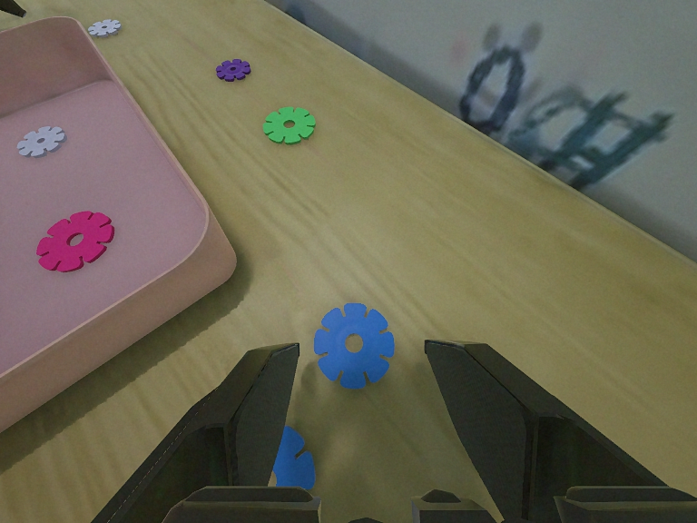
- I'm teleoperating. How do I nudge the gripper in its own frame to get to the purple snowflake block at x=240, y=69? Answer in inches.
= left by 4, up by 8, forward by 6
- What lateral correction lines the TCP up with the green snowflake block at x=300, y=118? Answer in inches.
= left by 2
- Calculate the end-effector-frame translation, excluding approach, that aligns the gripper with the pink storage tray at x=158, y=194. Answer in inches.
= left by 5, up by 3
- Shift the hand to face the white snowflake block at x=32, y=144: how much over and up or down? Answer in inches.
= left by 10, up by 5
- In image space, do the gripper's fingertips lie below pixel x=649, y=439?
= no
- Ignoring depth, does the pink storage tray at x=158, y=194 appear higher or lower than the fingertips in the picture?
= higher
